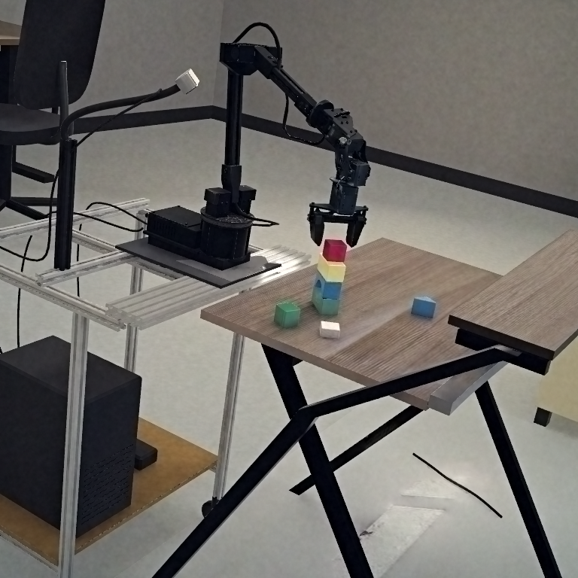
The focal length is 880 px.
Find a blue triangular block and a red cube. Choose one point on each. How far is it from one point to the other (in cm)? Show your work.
Blue triangular block: pixel (424, 304), depth ≈ 150.9 cm
Red cube: pixel (334, 249), depth ≈ 143.2 cm
Difference across the image ≈ 18.2 cm
Depth difference = 150.9 - 143.2 = 7.7 cm
Straight-line distance = √(difference across the image² + depth difference²) = √(18.2² + 7.7²) = 19.8 cm
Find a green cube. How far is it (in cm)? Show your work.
Position in the image: (284, 310)
Edges: (274, 315), (299, 315)
Size in pixels = 299 - 274 = 25 px
Physical size ≈ 3.9 cm
Depth = focal length · physical size / size in pixels = 880 · 3.9 / 25 = 137.3 cm
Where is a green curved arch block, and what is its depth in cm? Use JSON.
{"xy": [317, 298], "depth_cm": 148.9}
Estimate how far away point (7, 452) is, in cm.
172.6
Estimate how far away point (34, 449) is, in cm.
167.7
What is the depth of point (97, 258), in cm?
157.5
